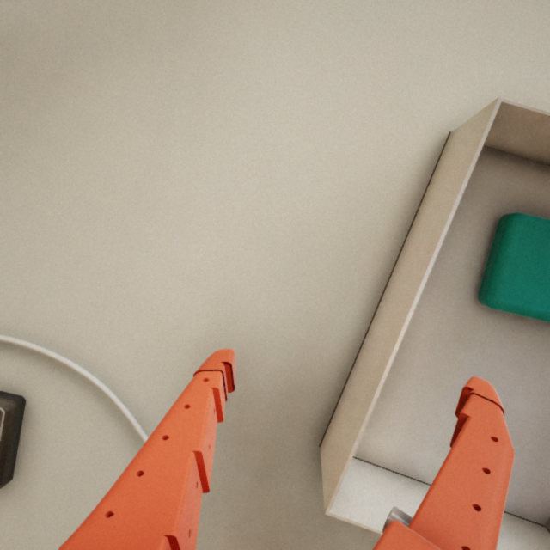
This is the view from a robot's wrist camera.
The range from the camera to point (83, 548) is 8.0 centimeters.
In camera coordinates, point (3, 346) has a depth of 22.0 centimeters.
Looking through the camera, point (525, 313) is about 18.7 centimeters away.
Point (127, 463) lies at roughly 22.1 centimeters from the camera.
Of point (391, 528) and point (97, 100), the one farther from the camera is point (97, 100).
